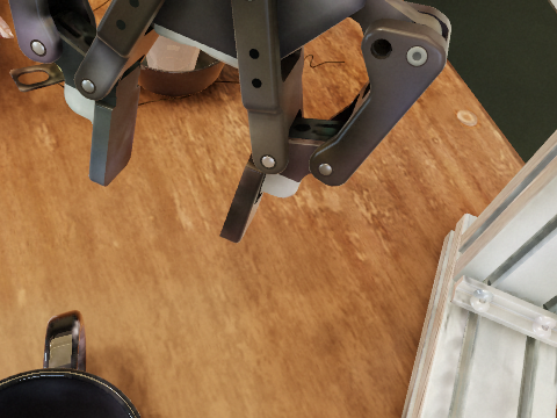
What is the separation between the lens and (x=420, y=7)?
17.5 centimetres

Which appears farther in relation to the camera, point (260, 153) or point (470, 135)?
point (470, 135)

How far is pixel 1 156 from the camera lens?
414 mm

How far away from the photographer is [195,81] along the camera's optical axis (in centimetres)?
45.7

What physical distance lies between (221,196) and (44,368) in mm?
201

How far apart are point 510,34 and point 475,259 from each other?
1817mm

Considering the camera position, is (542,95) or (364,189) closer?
(364,189)

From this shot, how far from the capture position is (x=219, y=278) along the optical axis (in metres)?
0.40

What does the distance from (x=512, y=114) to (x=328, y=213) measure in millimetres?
1471

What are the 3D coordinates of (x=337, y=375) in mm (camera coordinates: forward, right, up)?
(373, 37, -105)

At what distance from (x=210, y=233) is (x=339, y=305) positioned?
0.333 ft

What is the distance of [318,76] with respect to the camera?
1.706ft

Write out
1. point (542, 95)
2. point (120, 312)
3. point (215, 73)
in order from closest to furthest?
1. point (120, 312)
2. point (215, 73)
3. point (542, 95)

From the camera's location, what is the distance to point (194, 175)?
436mm

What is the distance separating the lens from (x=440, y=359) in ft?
1.15

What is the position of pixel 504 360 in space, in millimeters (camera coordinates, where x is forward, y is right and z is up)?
(358, 139, -93)

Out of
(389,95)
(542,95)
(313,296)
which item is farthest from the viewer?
(542,95)

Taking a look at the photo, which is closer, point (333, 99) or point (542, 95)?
point (333, 99)

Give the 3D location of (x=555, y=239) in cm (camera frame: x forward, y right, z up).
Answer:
(31.8, 15.1, -1.7)

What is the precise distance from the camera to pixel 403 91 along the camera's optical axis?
168 millimetres

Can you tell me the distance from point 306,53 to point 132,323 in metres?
0.29

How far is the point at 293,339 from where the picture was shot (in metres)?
0.38

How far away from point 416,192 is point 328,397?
0.18m
